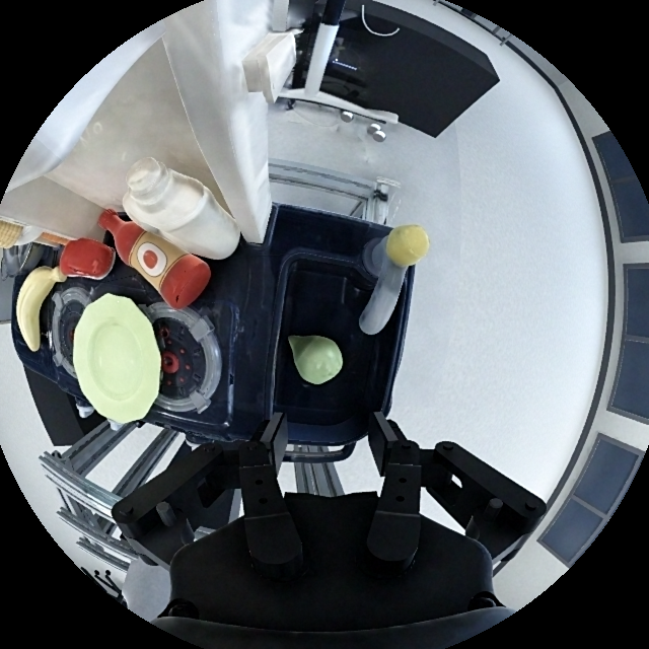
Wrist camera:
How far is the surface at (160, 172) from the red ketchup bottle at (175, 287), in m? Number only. 0.067
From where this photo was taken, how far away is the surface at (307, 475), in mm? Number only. 563
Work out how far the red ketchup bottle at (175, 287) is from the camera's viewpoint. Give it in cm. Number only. 11.5
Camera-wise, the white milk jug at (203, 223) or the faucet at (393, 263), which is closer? white milk jug
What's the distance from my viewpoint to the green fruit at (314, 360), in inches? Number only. 6.2
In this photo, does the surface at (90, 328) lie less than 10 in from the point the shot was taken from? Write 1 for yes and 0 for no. 1
